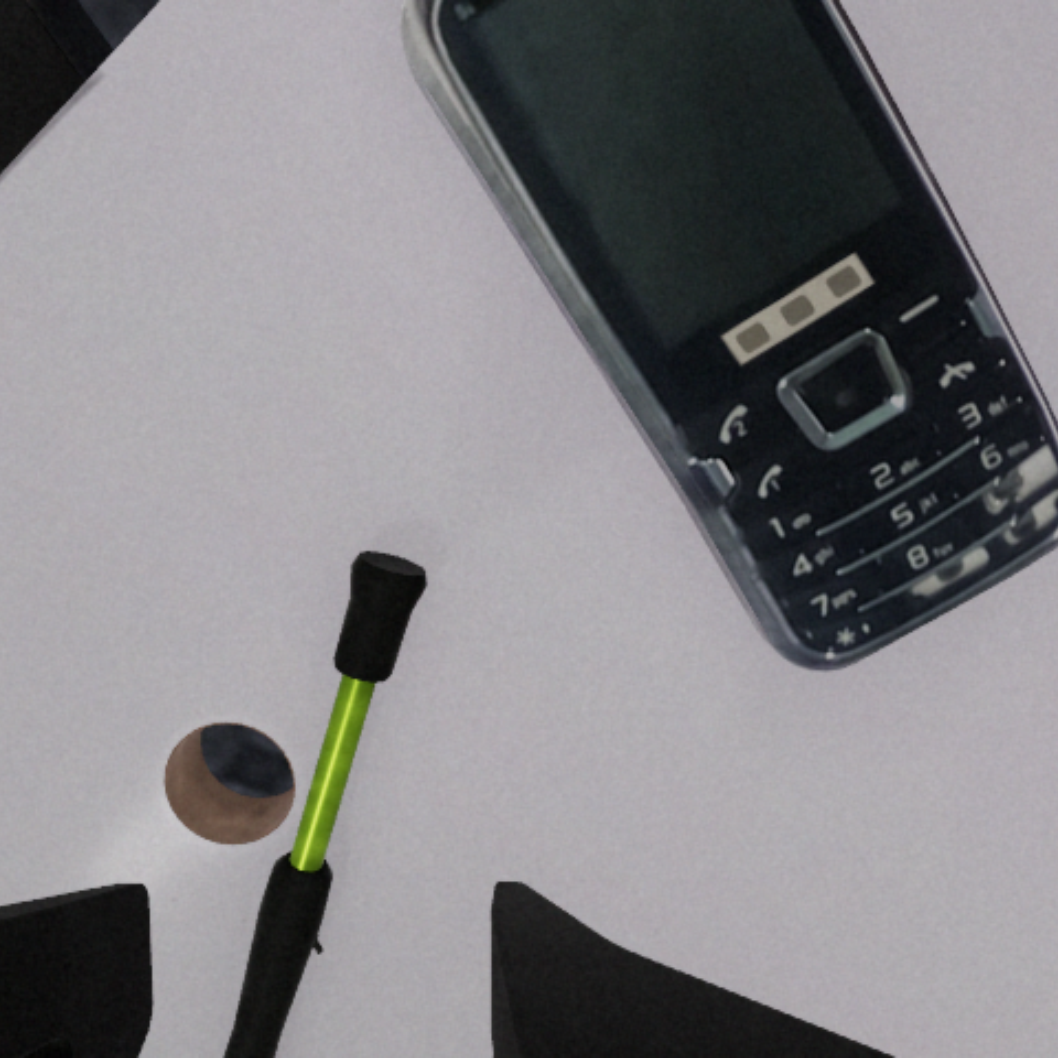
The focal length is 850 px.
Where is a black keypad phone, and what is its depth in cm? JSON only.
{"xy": [728, 263], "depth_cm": 12.1}
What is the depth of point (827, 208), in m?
0.12
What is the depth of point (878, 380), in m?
0.12
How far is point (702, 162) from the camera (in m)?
0.12
